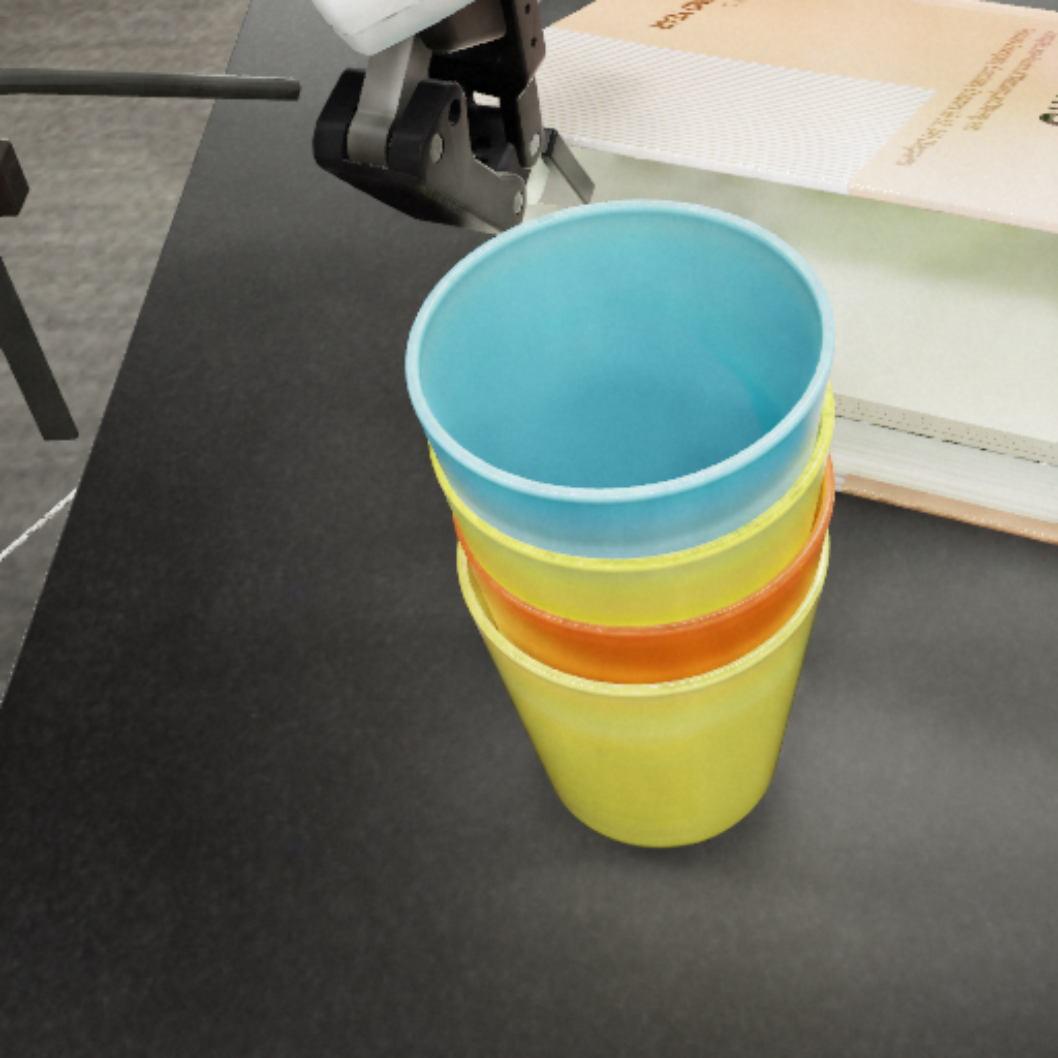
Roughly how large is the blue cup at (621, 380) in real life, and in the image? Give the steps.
Real size ≈ 7.6 cm
Endpoints: (407, 380), (828, 380)
Size in the image = 828 − 407 = 421 px
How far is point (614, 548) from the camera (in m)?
0.295
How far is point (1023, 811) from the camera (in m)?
0.393
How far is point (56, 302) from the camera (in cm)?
169.3
